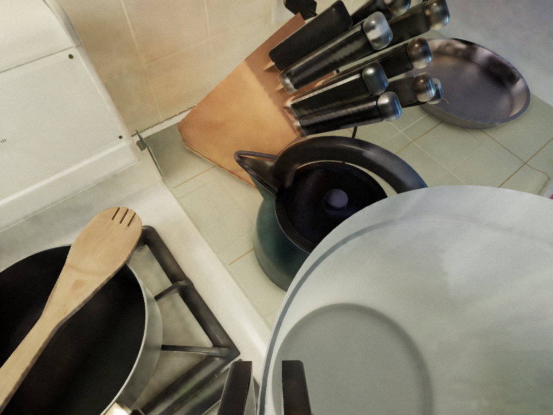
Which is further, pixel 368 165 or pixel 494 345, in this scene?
pixel 368 165

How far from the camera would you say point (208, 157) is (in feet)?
1.648

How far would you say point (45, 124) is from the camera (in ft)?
1.013

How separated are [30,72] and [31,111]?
3.5 cm

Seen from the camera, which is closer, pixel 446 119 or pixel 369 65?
pixel 369 65

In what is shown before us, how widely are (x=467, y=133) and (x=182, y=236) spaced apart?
0.543 metres

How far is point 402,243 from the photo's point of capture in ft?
0.479

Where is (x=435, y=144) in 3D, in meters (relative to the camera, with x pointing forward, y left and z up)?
(0.577, -0.287, 0.115)

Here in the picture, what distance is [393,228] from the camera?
0.129m

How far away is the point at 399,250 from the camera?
6.06 inches

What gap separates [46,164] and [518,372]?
0.417m

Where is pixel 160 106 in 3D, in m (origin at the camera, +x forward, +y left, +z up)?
(0.530, 0.193, 0.167)

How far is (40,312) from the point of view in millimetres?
382

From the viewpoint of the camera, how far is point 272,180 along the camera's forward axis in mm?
374

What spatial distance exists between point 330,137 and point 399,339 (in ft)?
0.612

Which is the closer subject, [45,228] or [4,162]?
[4,162]

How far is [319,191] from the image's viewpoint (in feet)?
1.262
